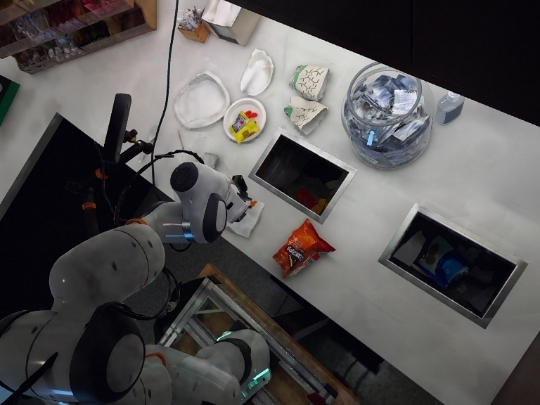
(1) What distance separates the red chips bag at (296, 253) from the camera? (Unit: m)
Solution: 1.01 m
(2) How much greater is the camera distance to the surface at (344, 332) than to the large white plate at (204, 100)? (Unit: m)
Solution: 0.43 m
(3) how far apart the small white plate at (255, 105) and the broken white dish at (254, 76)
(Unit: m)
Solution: 0.11 m
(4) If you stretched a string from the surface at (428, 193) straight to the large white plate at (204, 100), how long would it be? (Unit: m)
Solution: 0.79 m
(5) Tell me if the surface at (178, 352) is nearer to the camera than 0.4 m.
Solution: No
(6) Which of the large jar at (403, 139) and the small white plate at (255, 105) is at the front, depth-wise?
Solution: The large jar
